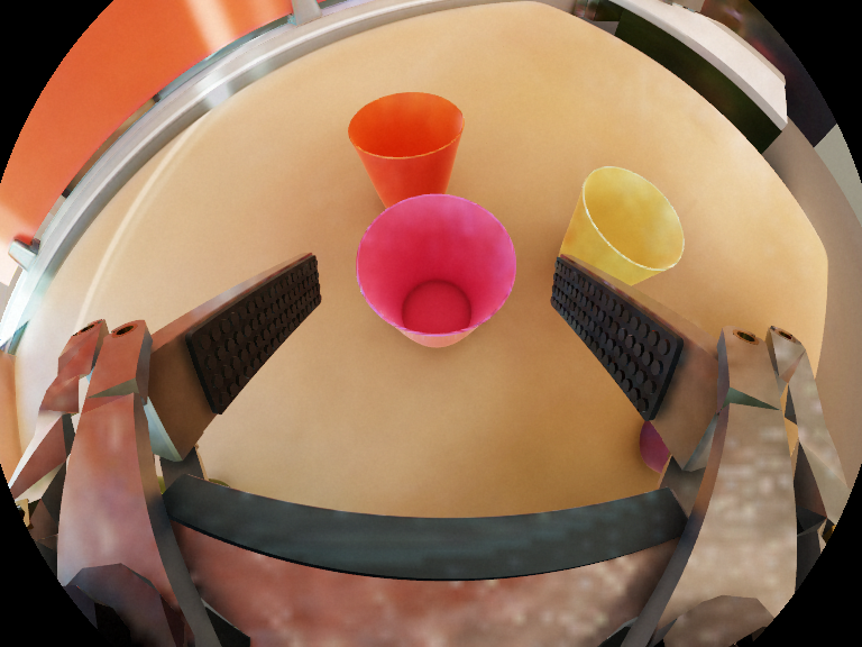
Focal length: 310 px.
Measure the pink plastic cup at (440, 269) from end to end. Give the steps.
Physical size: about 8.0 cm
Opposite edges: (382, 211), (489, 318)
Size in pixels = sqrt((489 - 382)^2 + (318 - 211)^2) = 151 px
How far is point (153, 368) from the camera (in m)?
0.040
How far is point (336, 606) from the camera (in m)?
0.013
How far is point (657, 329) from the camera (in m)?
0.053
